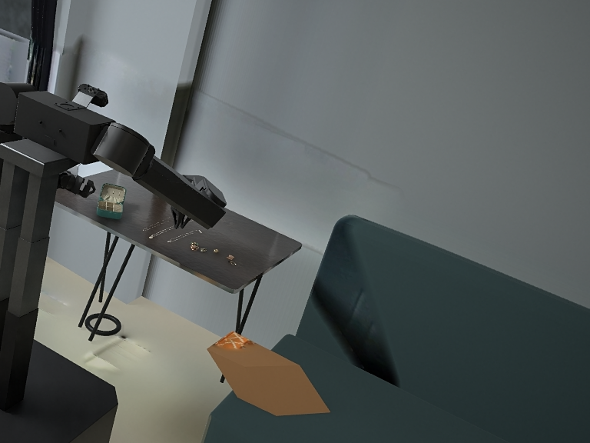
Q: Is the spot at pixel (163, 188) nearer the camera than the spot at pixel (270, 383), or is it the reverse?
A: The spot at pixel (163, 188).
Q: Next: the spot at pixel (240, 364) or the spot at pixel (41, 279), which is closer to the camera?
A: The spot at pixel (41, 279).
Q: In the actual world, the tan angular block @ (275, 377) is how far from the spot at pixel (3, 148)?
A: Approximately 3.8 ft.
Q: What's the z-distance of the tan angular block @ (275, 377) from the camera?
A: Approximately 7.3 ft.
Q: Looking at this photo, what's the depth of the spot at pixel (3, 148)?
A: Approximately 5.6 ft.
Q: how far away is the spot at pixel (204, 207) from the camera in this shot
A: Approximately 6.4 ft.
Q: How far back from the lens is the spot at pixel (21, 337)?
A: Approximately 6.2 ft.
